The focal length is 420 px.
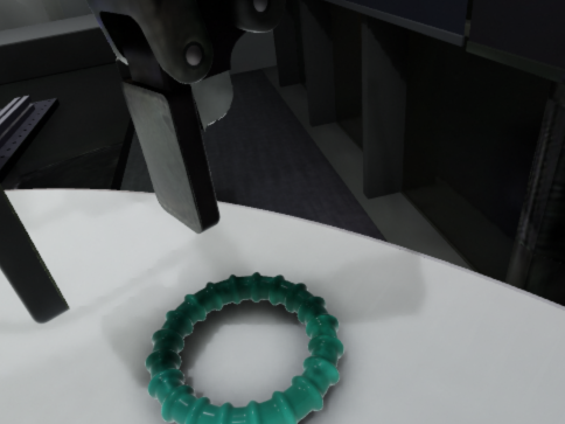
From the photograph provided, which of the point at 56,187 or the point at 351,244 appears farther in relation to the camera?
the point at 56,187

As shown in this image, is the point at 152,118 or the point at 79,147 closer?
the point at 152,118

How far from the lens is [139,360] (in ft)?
0.472

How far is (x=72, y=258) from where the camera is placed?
19.6 cm

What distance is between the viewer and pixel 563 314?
144 millimetres

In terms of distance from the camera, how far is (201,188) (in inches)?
3.98

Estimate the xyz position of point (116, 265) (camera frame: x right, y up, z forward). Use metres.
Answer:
(-0.076, -0.025, 0.188)

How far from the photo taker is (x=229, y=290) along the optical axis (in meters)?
0.155

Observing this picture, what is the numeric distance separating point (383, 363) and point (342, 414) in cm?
2.2

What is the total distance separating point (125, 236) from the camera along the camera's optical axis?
20.7cm

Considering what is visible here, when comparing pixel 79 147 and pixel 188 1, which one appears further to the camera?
pixel 79 147

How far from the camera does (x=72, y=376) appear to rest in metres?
0.140

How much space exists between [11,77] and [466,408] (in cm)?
119.3

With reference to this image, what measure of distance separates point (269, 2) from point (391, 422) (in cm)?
11.3

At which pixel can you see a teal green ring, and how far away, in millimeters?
[305, 387], 118 millimeters

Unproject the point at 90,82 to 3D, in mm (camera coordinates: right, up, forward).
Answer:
(-425, 286, 894)

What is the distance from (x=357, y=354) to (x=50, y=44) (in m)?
1.113

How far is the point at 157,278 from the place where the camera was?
0.178 meters
